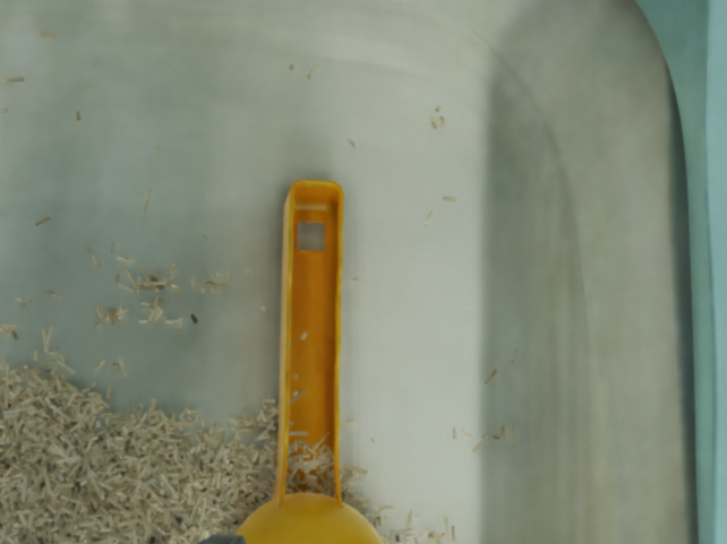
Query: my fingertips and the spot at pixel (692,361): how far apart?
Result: Looks like 167 mm.
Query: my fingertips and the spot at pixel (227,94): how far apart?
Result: Looks like 265 mm.
